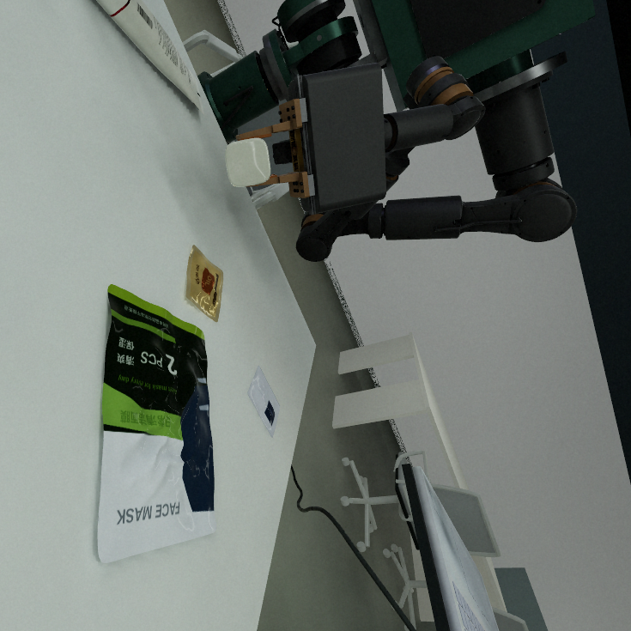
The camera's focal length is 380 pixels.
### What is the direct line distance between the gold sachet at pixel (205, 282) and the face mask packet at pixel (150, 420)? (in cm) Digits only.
16.2

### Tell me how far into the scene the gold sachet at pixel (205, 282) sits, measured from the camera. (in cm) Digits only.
36.5

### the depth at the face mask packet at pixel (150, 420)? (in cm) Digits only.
24.1

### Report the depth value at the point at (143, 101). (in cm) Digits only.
35.5

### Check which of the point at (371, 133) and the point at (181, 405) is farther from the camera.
point at (371, 133)

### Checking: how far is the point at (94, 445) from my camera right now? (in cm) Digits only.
19.9

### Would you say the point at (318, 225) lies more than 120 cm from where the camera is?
no

